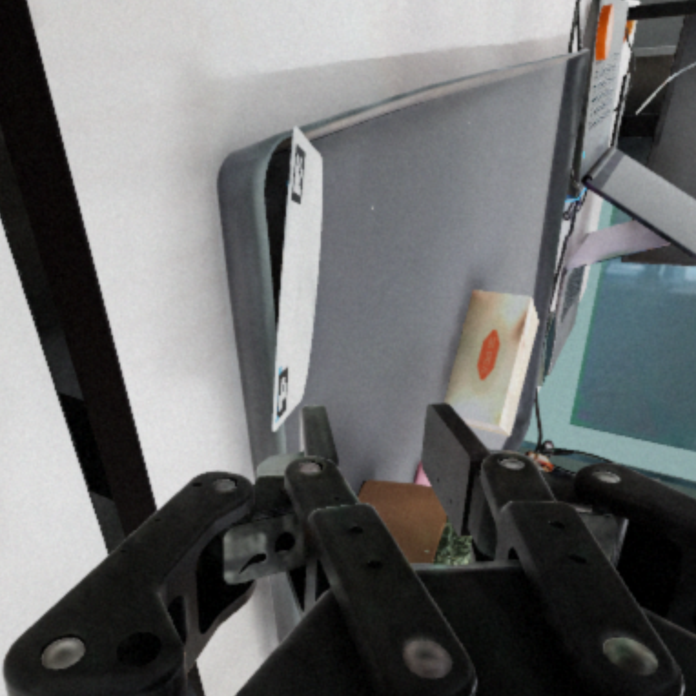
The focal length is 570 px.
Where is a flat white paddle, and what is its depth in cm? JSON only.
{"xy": [301, 310], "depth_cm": 26.8}
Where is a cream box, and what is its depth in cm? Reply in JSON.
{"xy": [489, 378], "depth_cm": 57.9}
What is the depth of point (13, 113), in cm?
17.4
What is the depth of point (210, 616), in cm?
11.4
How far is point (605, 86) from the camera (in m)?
1.013
